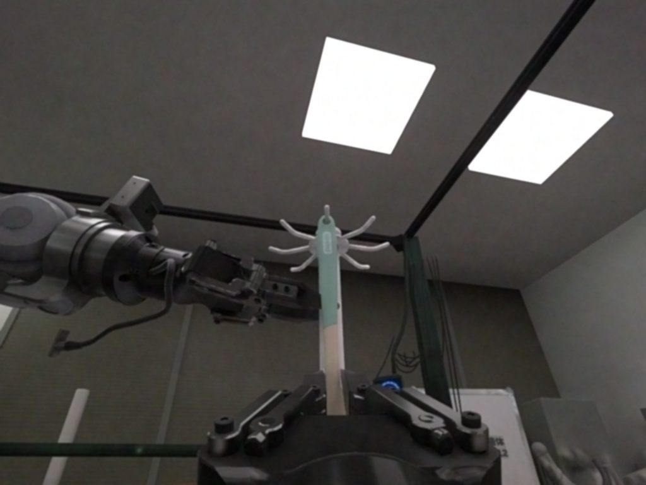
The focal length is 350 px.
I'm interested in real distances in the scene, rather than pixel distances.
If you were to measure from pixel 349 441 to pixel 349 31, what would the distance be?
199.4 centimetres

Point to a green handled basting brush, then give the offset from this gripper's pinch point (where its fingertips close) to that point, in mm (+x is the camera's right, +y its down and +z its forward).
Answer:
(329, 249), offset (-1, -76, 56)

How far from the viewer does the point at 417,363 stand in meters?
1.545

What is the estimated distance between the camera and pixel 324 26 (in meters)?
1.741

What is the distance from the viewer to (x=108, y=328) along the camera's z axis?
288mm

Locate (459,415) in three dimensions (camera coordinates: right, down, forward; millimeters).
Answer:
(46, 58, 118)

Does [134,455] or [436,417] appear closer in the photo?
[436,417]

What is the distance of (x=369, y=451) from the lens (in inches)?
4.26

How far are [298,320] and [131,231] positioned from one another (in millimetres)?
172

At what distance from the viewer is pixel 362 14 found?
1702 mm

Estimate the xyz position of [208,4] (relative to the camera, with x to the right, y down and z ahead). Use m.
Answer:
(-0.537, -1.114, 1.658)

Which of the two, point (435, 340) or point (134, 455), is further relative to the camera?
point (435, 340)

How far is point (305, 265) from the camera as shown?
0.358 m

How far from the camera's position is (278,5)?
1666 mm

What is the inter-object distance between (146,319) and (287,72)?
1926mm

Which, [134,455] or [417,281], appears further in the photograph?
[417,281]

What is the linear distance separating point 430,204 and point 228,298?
167.8 centimetres

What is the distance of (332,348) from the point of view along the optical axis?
228 mm
